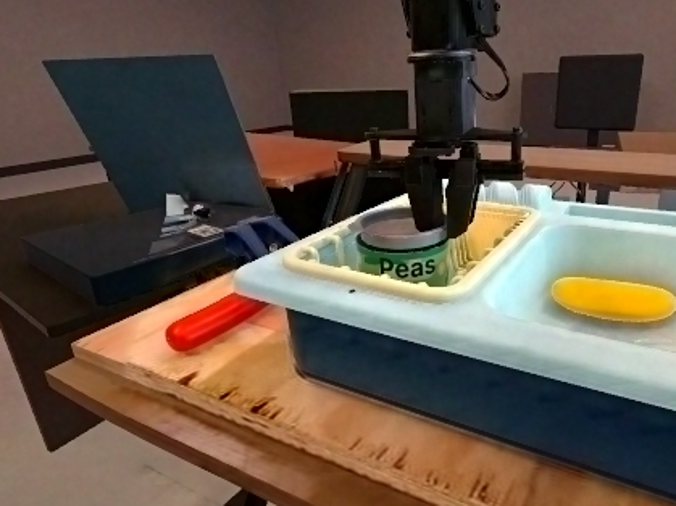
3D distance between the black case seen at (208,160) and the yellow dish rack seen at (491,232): 71 cm
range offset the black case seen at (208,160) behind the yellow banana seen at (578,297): 65 cm
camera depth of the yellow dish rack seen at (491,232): 37 cm
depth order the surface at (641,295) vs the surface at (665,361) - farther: The surface at (641,295)
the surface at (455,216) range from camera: 28 cm
